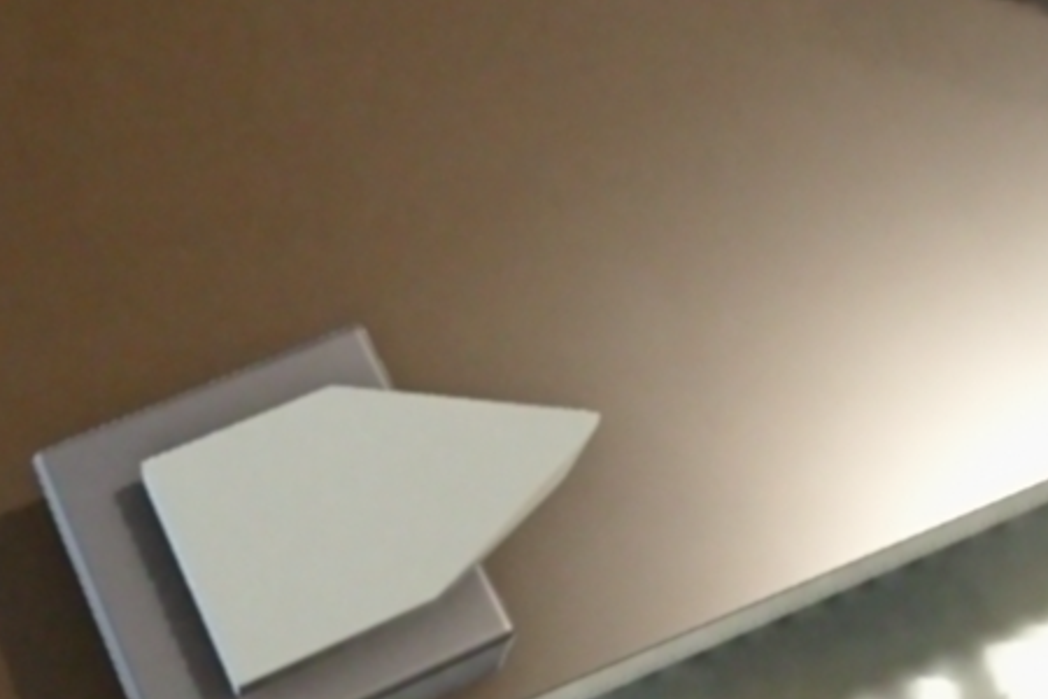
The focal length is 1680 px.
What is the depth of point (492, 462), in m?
0.450
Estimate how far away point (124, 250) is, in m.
0.529
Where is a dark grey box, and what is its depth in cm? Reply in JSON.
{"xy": [96, 516], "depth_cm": 44.9}
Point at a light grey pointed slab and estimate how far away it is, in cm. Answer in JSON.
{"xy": [268, 565], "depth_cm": 43.2}
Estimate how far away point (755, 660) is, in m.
0.892
